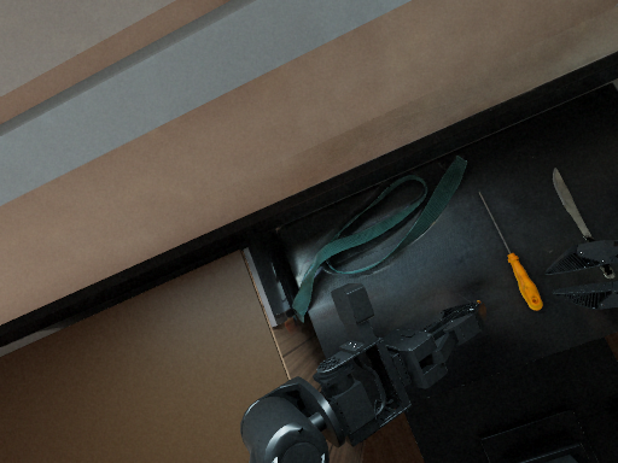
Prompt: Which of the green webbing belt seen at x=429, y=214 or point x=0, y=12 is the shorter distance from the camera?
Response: point x=0, y=12

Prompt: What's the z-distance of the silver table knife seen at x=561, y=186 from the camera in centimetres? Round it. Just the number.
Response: 69

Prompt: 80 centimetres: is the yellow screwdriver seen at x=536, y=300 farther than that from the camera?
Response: no

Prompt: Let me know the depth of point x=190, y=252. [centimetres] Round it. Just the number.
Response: 72

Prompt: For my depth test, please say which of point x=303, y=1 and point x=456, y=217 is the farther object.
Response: point x=456, y=217

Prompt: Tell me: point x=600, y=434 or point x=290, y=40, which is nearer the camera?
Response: point x=290, y=40

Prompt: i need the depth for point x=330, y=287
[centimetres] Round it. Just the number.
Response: 76

